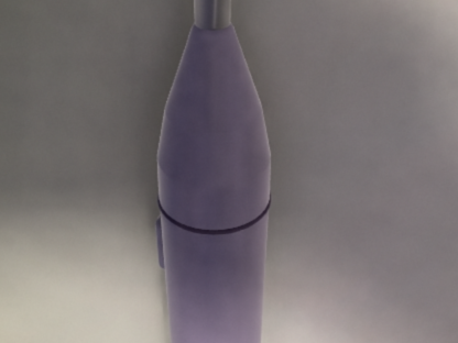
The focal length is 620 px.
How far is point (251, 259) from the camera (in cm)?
12.1
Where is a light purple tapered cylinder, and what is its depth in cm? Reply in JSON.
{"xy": [209, 179], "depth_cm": 10.6}
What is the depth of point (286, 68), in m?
0.118
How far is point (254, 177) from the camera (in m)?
0.109
